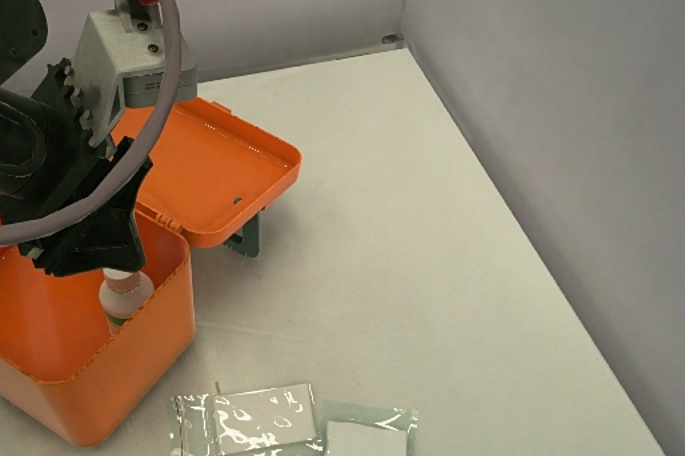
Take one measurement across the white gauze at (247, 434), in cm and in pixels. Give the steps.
Actual span ≈ 12.3 cm
Endpoints: (170, 444), (316, 426)
Apparent span = √((316 − 170)² + (444 − 426)²) = 147 px
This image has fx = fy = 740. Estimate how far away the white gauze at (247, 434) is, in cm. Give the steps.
Distance = focal length × actual span / apparent span = 740 × 12.3 / 147 = 61.9 cm
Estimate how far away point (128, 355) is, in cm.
56.3
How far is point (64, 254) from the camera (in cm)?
43.8
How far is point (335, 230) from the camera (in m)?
0.766
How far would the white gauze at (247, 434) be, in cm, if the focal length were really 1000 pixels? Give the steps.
Distance = focal length × actual span / apparent span = 1000 × 12.3 / 147 = 83.7 cm
